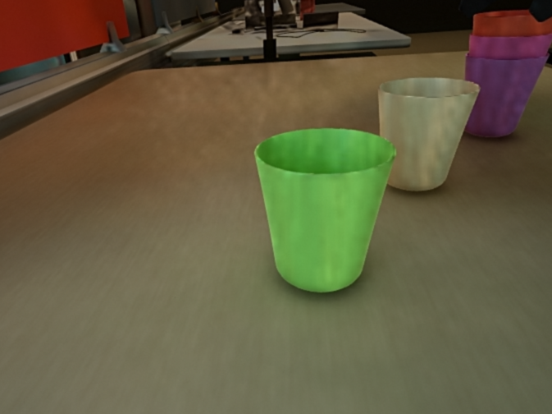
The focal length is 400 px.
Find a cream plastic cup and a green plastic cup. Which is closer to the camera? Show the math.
Cream plastic cup: at (419, 164), depth ≈ 34.1 cm
Green plastic cup: at (315, 182), depth ≈ 20.0 cm
Comparison: 20.0 < 34.1
Closer to the camera: green plastic cup
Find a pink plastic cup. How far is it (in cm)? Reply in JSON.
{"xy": [481, 50], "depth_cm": 42.6}
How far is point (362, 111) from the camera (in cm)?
60.3
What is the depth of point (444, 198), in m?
0.348
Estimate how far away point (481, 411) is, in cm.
17.7
